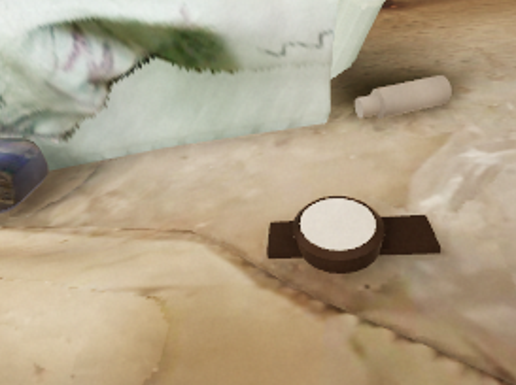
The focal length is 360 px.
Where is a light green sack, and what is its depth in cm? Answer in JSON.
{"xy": [150, 14], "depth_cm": 26.4}
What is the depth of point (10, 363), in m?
0.132
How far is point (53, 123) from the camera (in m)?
0.273
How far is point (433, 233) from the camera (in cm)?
16.9
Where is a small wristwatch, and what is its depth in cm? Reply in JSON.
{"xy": [346, 250], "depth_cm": 15.7}
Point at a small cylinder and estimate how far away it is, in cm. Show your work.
Position in the image: (430, 95)
Edges: (355, 108), (451, 87)
Apparent span = sqrt((451 - 355)^2 + (108 - 87)^2) = 98 px
Physical span: about 7.4 cm
Depth = focal length * physical span / apparent span = 360 * 7.4 / 98 = 27.2 cm
